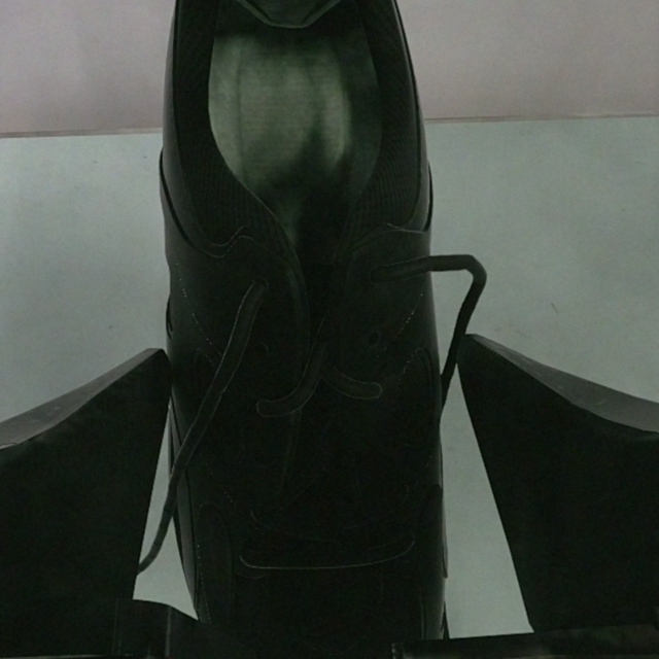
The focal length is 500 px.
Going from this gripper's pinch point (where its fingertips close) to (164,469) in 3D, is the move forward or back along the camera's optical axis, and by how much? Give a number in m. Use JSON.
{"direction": "forward", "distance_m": 0.147}

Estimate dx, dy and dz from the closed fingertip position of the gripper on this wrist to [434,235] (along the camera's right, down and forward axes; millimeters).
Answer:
(91, -79, 268)

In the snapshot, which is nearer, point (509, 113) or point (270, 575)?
point (270, 575)

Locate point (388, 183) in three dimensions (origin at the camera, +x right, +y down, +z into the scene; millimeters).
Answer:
(14, -35, 120)

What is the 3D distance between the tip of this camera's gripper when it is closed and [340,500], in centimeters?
5.0

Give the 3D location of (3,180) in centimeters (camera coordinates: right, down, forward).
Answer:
(-27.5, -12.6, 42.3)

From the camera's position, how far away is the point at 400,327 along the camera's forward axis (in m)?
0.126

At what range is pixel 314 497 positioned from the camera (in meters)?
0.147

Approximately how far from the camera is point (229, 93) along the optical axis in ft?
0.592

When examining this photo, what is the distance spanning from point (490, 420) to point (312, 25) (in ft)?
0.499

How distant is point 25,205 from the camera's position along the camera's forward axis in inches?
16.07

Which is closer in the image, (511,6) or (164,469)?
(164,469)

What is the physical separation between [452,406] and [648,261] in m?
0.226

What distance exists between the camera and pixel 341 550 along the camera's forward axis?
0.139 meters

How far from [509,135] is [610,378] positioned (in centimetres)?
27.5

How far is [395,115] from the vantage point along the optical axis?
132mm

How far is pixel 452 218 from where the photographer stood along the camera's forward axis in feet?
1.399

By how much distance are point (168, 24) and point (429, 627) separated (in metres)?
0.475

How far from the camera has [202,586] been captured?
0.160 meters

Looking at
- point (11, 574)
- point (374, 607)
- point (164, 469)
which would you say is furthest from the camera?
point (164, 469)

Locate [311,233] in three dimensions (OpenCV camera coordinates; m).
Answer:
(-0.007, -0.036, 0.189)

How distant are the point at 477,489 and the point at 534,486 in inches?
7.94

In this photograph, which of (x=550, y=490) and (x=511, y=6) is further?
(x=511, y=6)

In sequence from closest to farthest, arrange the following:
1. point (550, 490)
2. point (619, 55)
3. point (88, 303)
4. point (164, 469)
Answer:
1. point (550, 490)
2. point (164, 469)
3. point (88, 303)
4. point (619, 55)

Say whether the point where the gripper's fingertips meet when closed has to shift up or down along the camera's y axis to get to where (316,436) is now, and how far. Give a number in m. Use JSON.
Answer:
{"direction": "down", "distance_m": 0.028}

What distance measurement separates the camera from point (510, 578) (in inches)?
10.62

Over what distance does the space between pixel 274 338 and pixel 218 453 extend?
0.045 meters
